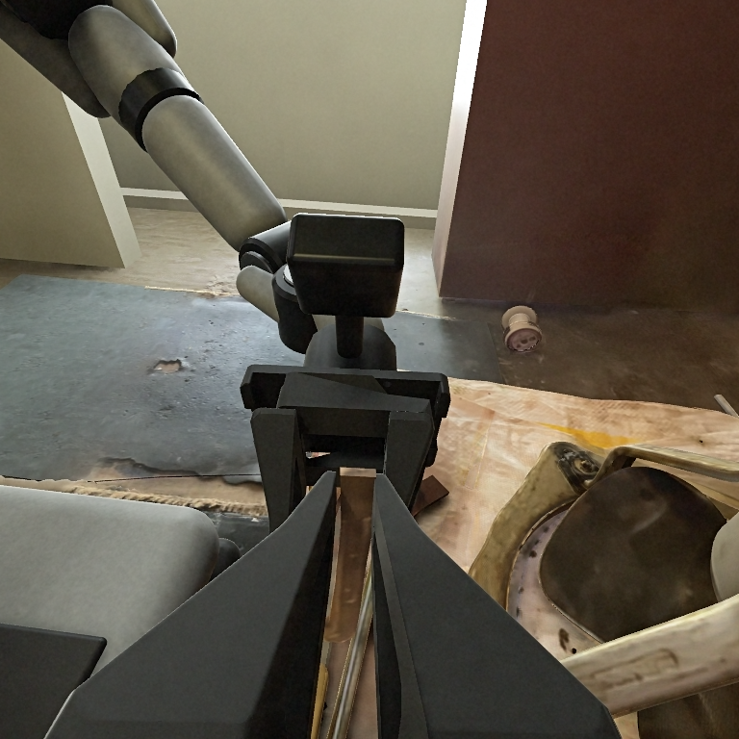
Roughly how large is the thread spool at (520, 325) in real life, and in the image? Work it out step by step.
Physical span ≈ 11.5 cm
Opposite edges: (519, 306), (523, 351)
Span in the image = √((523 - 519)² + (351 - 306)²) = 45 px
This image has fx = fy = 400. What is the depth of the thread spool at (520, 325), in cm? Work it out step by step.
Depth = focal length · physical span / span in the image = 400 · 11.5 / 45 = 102.2 cm
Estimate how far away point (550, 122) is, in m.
0.93
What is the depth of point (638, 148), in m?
0.95
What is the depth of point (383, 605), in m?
0.09
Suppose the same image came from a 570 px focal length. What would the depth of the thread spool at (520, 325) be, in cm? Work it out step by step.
Depth = focal length · physical span / span in the image = 570 · 11.5 / 45 = 145.7 cm
